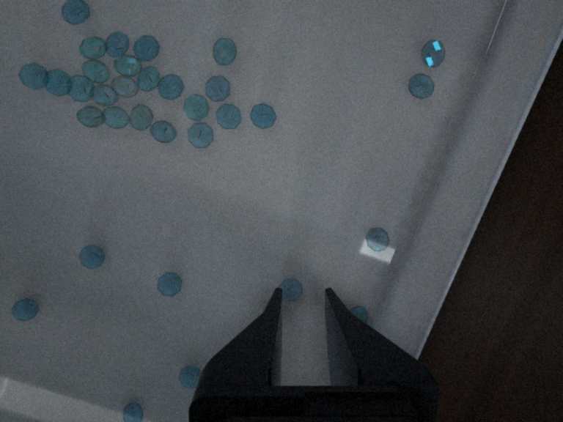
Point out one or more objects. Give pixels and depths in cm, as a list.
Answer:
- blue clear bead (292, 288): 20.4 cm

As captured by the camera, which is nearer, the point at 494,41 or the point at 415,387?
the point at 415,387

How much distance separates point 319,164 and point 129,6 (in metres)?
0.10

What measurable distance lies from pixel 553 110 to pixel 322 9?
110 millimetres

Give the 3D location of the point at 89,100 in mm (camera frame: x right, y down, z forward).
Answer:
(-82, -47, 194)

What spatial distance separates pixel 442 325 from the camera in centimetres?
22.0

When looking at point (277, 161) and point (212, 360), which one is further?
point (277, 161)

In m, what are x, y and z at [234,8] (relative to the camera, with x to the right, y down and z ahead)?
(-0.020, -0.084, 0.188)

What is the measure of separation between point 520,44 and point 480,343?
0.14 m

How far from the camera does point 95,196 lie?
203 mm

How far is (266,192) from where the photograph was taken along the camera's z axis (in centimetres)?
20.3

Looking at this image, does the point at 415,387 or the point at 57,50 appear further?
the point at 57,50

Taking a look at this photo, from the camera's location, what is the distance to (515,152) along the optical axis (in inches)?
8.01

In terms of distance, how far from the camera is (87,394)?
0.22m

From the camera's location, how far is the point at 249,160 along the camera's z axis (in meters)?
0.20

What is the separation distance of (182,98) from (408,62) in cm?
9.8

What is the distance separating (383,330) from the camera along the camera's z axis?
0.21 metres

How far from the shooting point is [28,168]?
200mm
